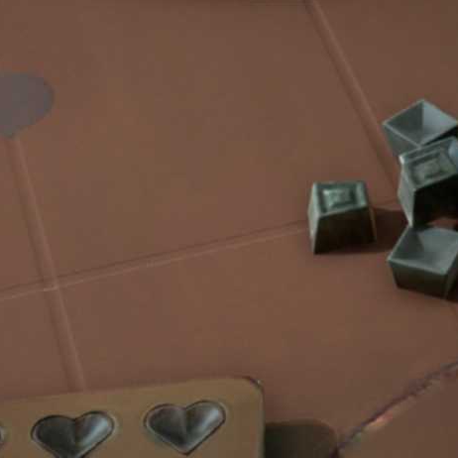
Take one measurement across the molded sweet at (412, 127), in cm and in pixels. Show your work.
Physical span ≈ 2.7 cm
Edge pixels: (386, 136), (449, 116)
Apparent span = sqrt((449 - 386)^2 + (136 - 116)^2) = 66 px
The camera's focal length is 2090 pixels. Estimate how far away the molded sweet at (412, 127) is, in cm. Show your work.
Depth = focal length * physical span / apparent span = 2090 * 2.7 / 66 = 85.5 cm
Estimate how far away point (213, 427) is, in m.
0.736
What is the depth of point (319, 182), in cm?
83.9
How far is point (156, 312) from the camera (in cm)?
81.1
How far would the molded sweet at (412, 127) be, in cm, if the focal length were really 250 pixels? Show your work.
Depth = focal length * physical span / apparent span = 250 * 2.7 / 66 = 10.2 cm
